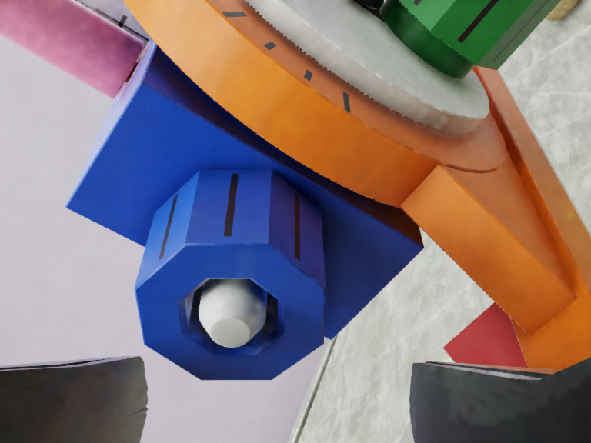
Input: Depth estimate for the spot at pixel [458, 371], please. [centimetres]
Output: It's 8.9 cm away.
Input: farther from camera: the blue nut at [282, 238] or the spot at pixel [118, 38]?
Output: The spot at pixel [118, 38], it's more distant.
Input: What distance separates the spot at pixel [172, 217] from the camera in centimetres?
Output: The spot at pixel [172, 217] sits about 11.8 cm away.
Input: Where along the depth axis is the spot at pixel [530, 23], counting from the camera in centimetres?
Output: Maybe 14.4 cm.
Input: Does the spot at pixel [246, 143] or the spot at pixel [420, 24] sit farther from the camera?
Output: The spot at pixel [420, 24] is farther.
